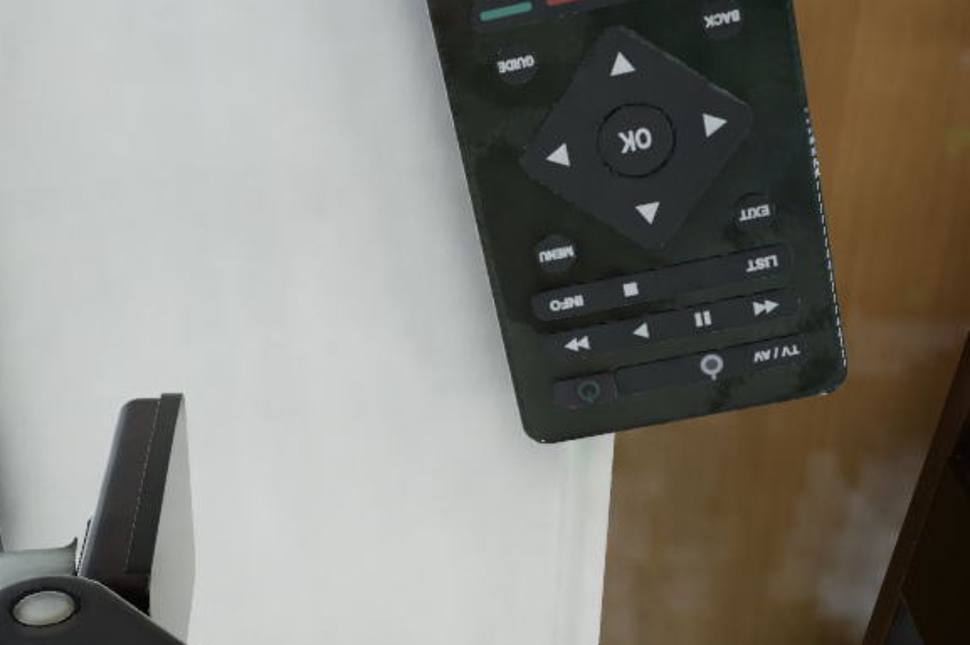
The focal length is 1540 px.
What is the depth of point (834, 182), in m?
0.915
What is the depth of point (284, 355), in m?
0.290
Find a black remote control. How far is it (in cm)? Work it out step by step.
Pixel: (643, 264)
Edge pixels: (449, 109), (800, 46)
Apparent size = √((800 - 449)² + (109 - 46)²) = 357 px
Real size ≈ 5.5 cm
Distance = focal length × real size / apparent size = 1540 × 5.5 / 357 = 23.7 cm
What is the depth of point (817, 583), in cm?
100.1
